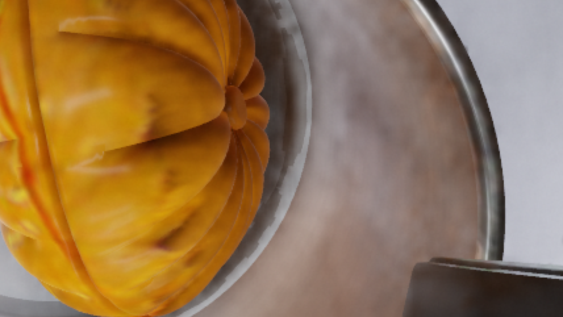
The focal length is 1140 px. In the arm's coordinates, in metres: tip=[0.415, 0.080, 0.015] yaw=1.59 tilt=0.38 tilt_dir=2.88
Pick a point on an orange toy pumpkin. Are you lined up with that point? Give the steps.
Orange toy pumpkin: at (125, 59)
Where the gripper would land: (112, 189)
Error right in the picture: about 0.002 m
Error up in the picture: about 0.015 m
Picture right, in the arm's axes = (cos(yaw), sin(yaw)) = (cos(1.59), sin(1.59)) = (-0.019, 1.000)
Picture up, in the arm's axes = (-sin(yaw), cos(yaw)) = (-1.000, -0.019)
Move = error right * picture right + error up * picture up = 0.002 * (-0.019, 1.000) + 0.015 * (-1.000, -0.019) = (-0.015, 0.002) m
New position = tip + move = (0.415, 0.080) + (-0.015, 0.002) = (0.400, 0.082) m
Distance to move = sqrt((-0.015)^2 + 0.002^2) = 0.015 m
Lined up (within 0.02 m)? 0.015 < 0.02, so yes
